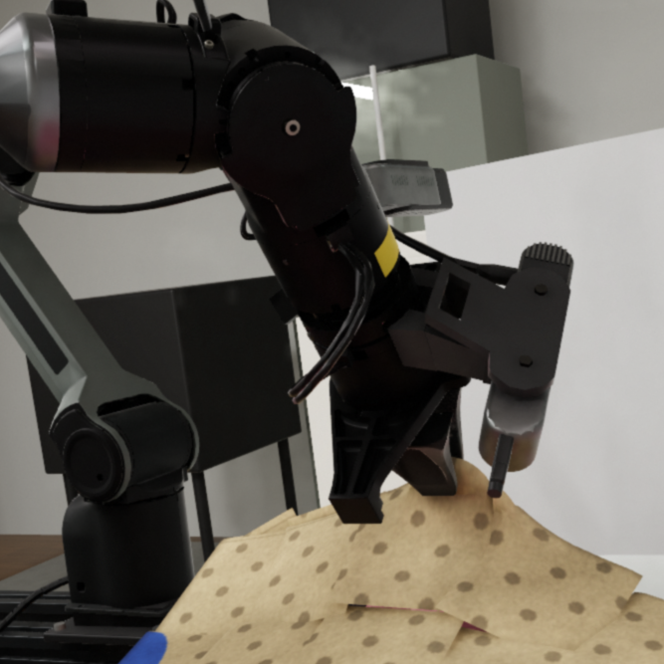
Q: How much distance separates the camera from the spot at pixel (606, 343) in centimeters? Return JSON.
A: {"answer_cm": 118.3}
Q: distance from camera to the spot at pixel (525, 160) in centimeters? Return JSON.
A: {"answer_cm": 124.4}
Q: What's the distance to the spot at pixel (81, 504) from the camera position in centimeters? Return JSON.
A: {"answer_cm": 80.6}
